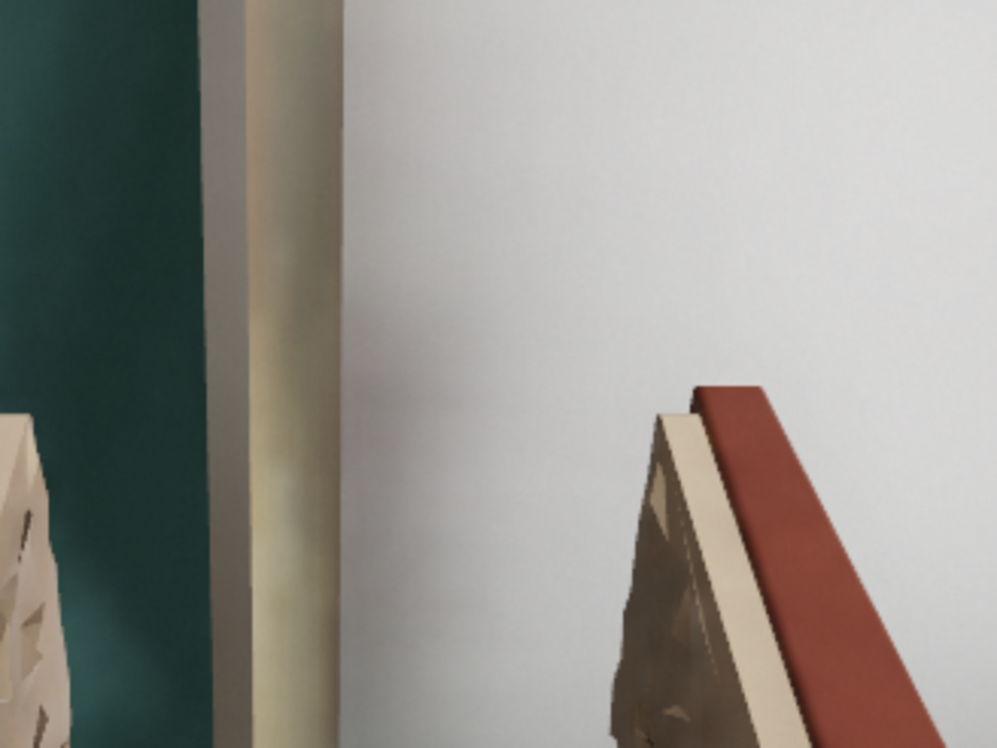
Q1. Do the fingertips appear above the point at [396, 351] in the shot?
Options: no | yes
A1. no

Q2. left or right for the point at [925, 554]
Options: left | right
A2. right

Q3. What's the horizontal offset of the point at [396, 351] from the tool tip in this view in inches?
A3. Right: 0.2 inches

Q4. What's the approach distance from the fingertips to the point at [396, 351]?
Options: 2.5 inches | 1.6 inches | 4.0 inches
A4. 1.6 inches

